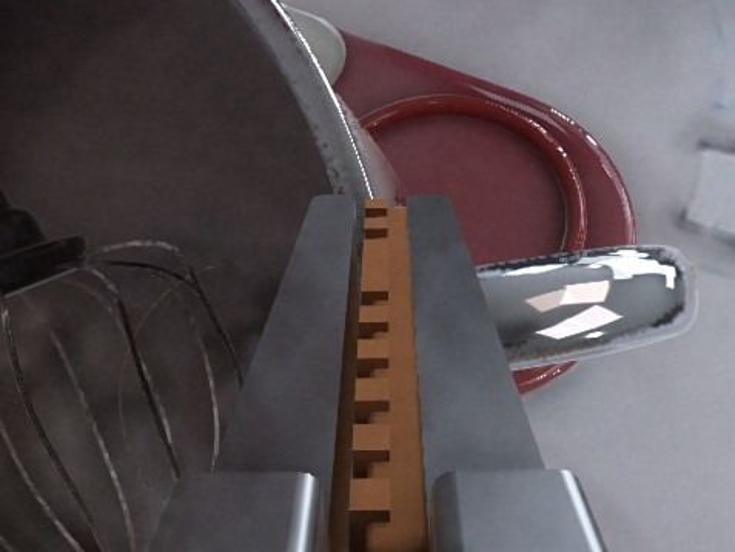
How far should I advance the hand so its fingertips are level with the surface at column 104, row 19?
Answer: approximately 5.8 inches
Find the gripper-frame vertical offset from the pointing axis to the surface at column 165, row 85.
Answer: down: 1.2 inches
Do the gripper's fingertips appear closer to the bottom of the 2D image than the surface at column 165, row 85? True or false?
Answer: true
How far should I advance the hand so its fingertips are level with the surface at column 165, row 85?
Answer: approximately 6.8 inches
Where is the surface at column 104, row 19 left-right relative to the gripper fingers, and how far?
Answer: left: 3.1 inches
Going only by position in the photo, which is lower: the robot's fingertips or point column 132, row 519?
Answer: point column 132, row 519
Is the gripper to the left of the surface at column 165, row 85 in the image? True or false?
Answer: false
